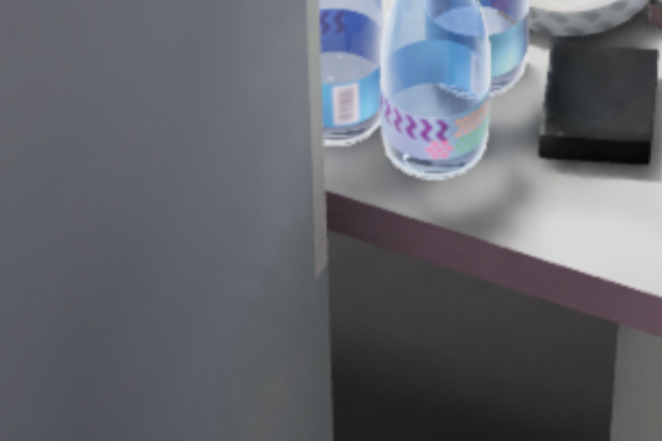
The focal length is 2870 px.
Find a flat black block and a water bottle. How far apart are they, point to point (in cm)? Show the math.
Flat black block: pixel (618, 124), depth ≈ 171.3 cm
Water bottle: pixel (433, 124), depth ≈ 166.7 cm
Difference in the image plane ≈ 11.1 cm
Depth difference = 171.3 − 166.7 = 4.6 cm
Distance = √(difference in the image plane² + depth difference²) = √(11.1² + 4.6²) = 12.0 cm
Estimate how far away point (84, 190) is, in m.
1.34
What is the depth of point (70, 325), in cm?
137.5
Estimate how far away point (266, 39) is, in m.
1.53
